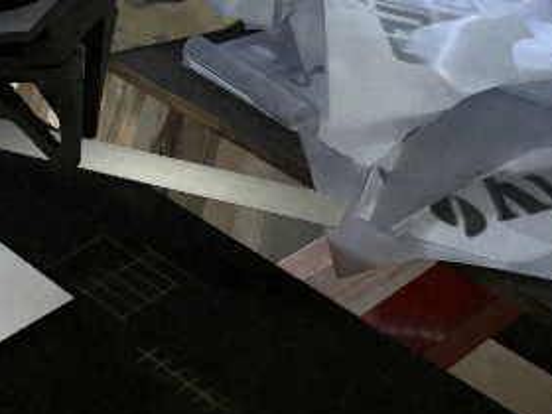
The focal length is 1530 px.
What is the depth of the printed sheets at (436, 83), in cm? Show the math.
True span: about 10.4 cm
Edge pixels: (323, 83), (502, 83)
Apparent span = 502 - 323 = 179 px
Depth = focal length * true span / apparent span = 1530 * 10.4 / 179 = 88.9 cm
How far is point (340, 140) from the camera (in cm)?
84.6
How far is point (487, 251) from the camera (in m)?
0.839
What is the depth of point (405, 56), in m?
0.887
